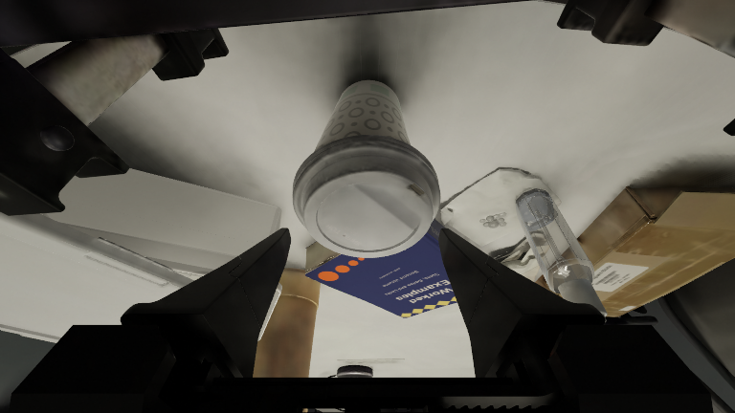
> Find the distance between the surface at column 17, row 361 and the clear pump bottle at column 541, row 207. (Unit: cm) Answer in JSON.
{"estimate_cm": 204.5}
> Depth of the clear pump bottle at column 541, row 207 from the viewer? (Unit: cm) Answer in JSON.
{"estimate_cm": 29.8}
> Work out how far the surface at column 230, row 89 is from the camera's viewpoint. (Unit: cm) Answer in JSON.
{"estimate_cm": 23.6}
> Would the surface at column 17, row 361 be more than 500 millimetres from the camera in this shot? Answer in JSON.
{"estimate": true}
